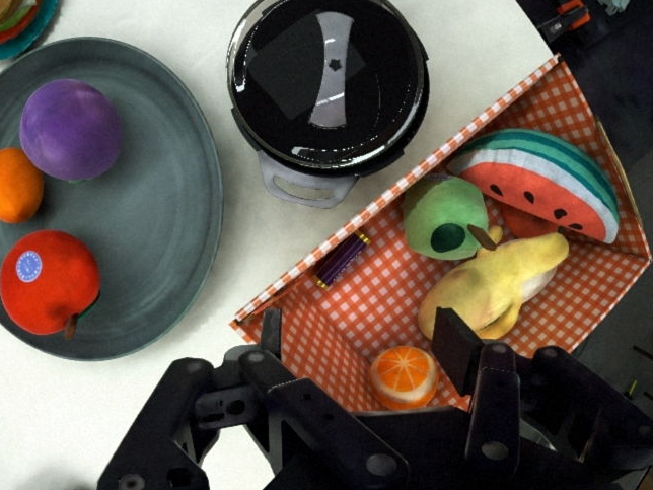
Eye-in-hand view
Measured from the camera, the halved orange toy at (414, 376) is 27.6 centimetres away.
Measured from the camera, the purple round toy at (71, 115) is 19.4 centimetres away.
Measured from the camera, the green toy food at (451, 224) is 22.9 centimetres away.
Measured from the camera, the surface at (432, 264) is 31.5 centimetres away.
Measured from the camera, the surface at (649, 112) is 37.5 centimetres away.
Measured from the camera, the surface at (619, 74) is 36.1 centimetres away.
